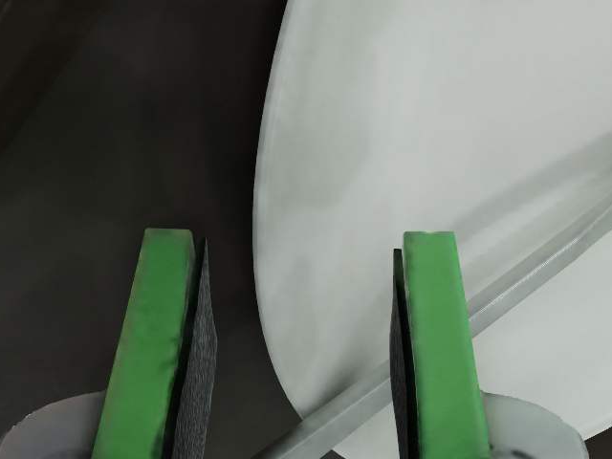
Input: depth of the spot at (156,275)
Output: approximately 11.3 centimetres
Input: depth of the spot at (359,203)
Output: approximately 14.7 centimetres
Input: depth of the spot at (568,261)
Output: approximately 18.0 centimetres
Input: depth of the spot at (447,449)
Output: approximately 9.4 centimetres
